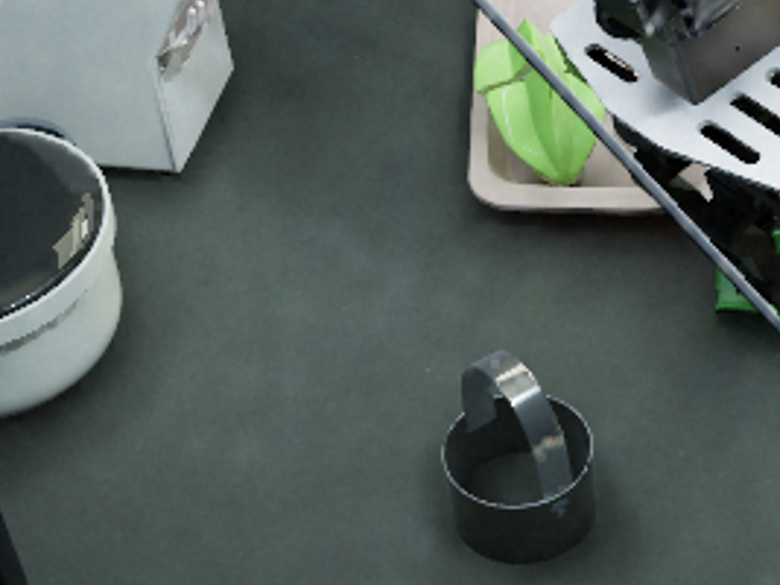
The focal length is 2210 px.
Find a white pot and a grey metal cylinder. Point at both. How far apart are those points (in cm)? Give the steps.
White pot: at (4, 367), depth ≈ 82.3 cm
Grey metal cylinder: at (512, 419), depth ≈ 80.2 cm
Difference in the image plane ≈ 19.0 cm
Depth difference = 82.3 - 80.2 = 2.1 cm
Straight-line distance = sqrt(difference in the image plane^2 + depth difference^2) = sqrt(19.0^2 + 2.1^2) = 19.1 cm
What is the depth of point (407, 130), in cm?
95.2
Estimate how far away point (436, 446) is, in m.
0.82
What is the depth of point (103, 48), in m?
0.90
